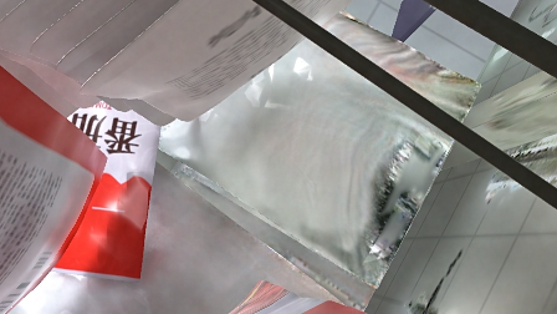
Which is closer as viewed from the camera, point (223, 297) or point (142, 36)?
point (142, 36)

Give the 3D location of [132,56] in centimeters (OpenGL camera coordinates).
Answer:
(-3.6, 2.4, -14.2)

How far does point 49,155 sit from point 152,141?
0.137 meters

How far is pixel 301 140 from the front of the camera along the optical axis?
1.328 feet

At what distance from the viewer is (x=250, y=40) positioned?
195mm

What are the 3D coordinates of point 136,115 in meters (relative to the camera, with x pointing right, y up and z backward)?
(-0.088, 0.026, -0.363)

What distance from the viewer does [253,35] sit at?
0.627 feet

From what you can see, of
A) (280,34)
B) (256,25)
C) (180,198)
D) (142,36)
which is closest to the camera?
(142,36)

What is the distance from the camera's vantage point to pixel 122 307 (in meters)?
0.347

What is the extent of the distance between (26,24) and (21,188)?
3.55 inches

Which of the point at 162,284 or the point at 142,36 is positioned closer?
the point at 142,36

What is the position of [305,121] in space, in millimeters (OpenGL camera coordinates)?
(18, 24, -403)

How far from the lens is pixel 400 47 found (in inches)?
16.97

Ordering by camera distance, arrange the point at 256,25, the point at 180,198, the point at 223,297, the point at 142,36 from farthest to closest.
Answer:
the point at 180,198 → the point at 223,297 → the point at 256,25 → the point at 142,36

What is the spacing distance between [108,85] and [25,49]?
0.084 feet

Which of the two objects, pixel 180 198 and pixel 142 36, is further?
pixel 180 198

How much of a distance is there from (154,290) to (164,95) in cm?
16.5

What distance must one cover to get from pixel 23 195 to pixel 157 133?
0.491 ft

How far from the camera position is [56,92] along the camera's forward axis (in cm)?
23.7

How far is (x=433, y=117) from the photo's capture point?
137 millimetres

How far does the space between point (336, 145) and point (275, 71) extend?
0.065m

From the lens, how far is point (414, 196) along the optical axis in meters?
0.431

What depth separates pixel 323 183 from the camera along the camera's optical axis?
41.3 centimetres
